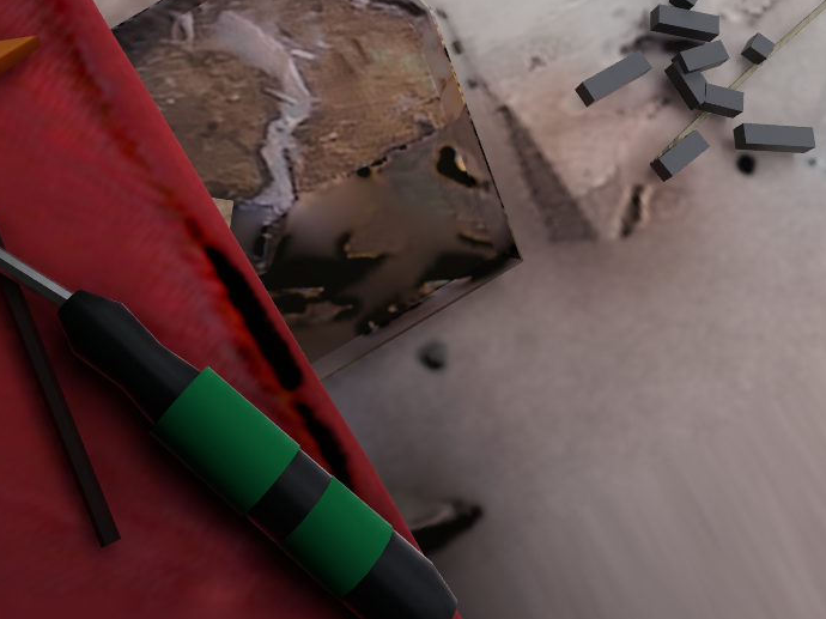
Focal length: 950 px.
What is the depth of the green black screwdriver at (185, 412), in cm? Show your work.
Real span ~ 2.4 cm
Edge pixels: (160, 442), (219, 375)
Span in the image = sqrt((219 - 160)**2 + (442 - 375)**2) = 89 px
Distance = focal length * real span / span in the image = 950 * 2.4 / 89 = 25.6 cm
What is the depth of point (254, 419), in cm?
25.7
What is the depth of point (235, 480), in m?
0.250
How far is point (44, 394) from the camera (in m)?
0.261
